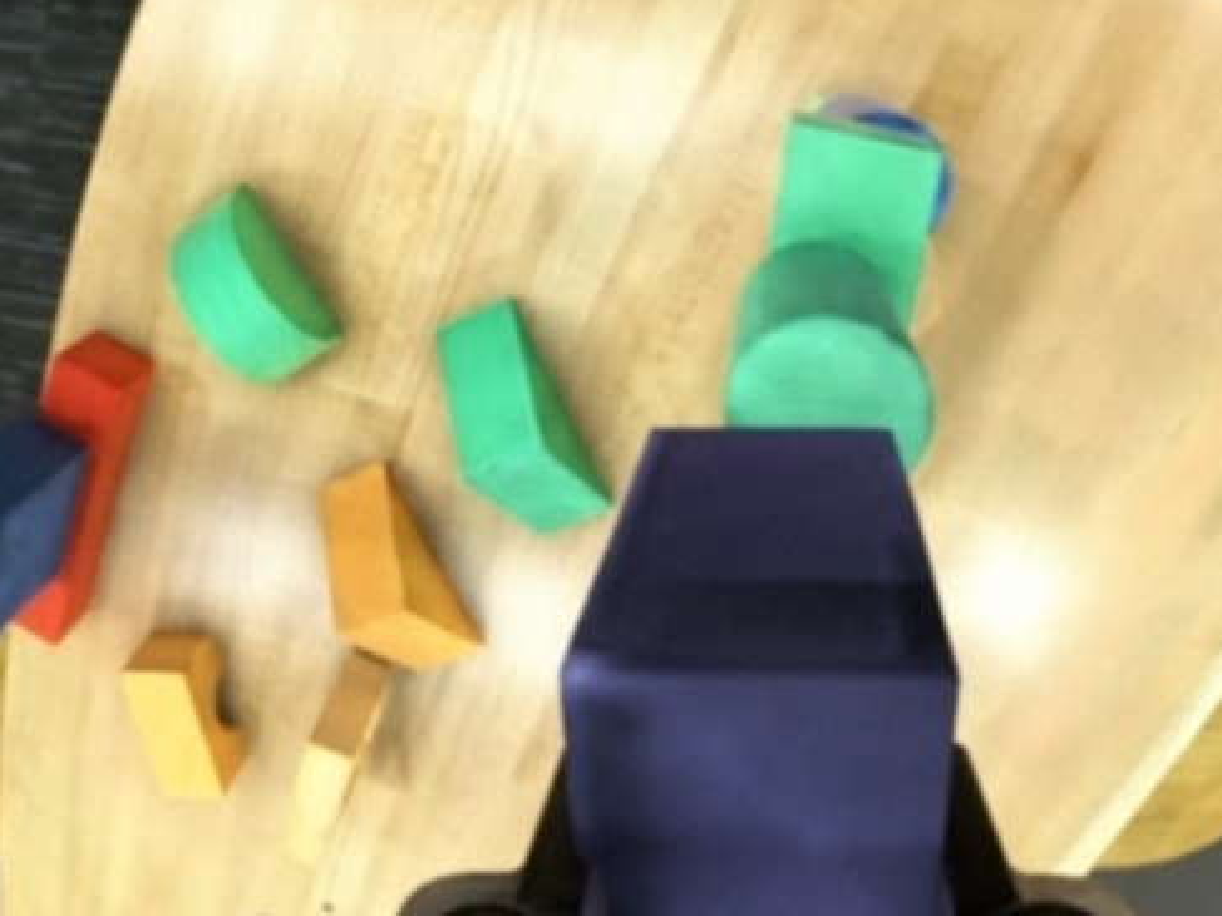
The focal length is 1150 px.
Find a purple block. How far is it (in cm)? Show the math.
Location: (784, 756)
Edges: (570, 801), (947, 801)
Size in pixels = 947 − 570 = 377 px
Real size ≈ 3.6 cm
Distance = focal length × real size / size in pixels = 1150 × 3.6 / 377 = 11.0 cm
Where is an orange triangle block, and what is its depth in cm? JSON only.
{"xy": [382, 558], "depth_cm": 47.4}
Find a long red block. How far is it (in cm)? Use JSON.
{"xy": [114, 387], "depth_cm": 43.3}
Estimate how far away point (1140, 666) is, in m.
0.541
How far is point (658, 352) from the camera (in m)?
0.471
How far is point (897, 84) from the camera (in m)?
0.423
